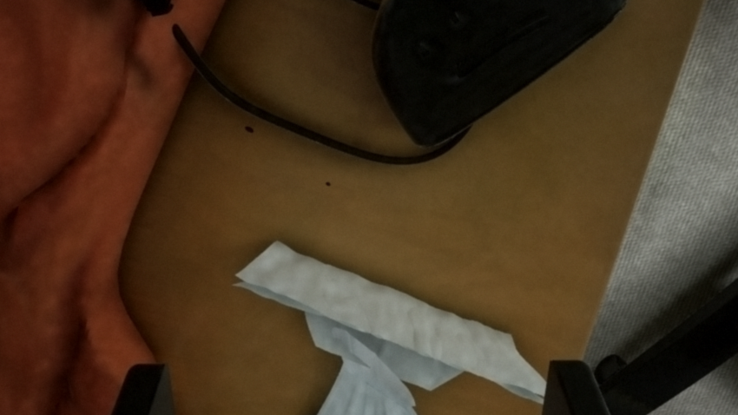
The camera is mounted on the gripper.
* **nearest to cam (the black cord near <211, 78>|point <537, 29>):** point <537, 29>
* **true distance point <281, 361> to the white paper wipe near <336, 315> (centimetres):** 8
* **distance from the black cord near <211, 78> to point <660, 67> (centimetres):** 19
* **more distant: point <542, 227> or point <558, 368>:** point <542, 227>
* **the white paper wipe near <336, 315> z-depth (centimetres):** 34
